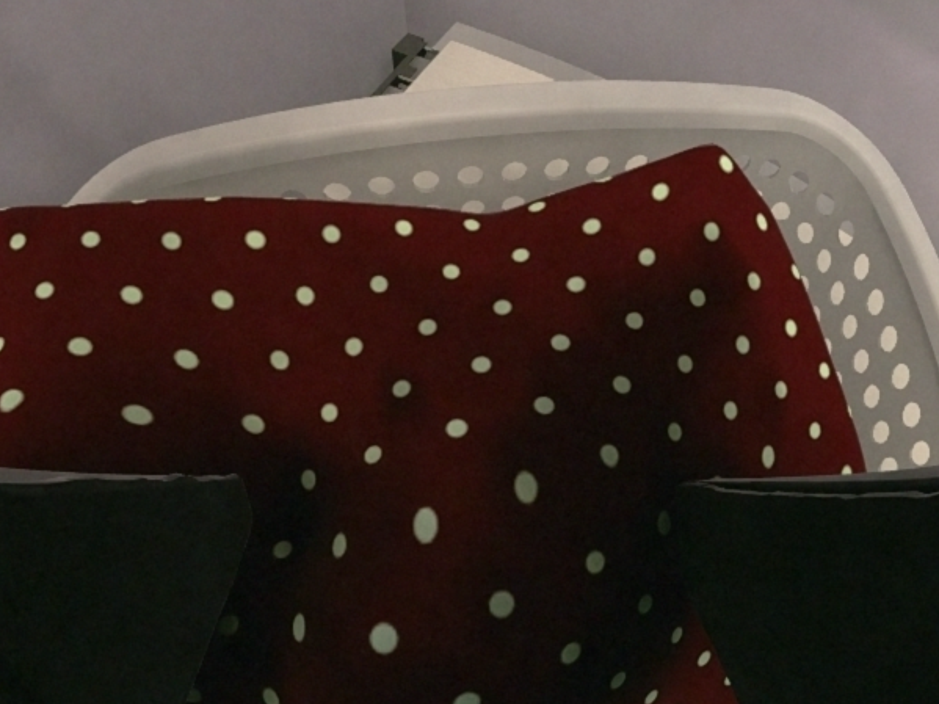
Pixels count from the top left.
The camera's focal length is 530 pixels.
According to the wrist camera, point (673, 54) sits relative to the claw's center line at 3.0 inches up.
Looking down the gripper's axis, the fingertips are behind point (673, 54) by 8.1 inches.
To line up with point (673, 54), the gripper must shift right.
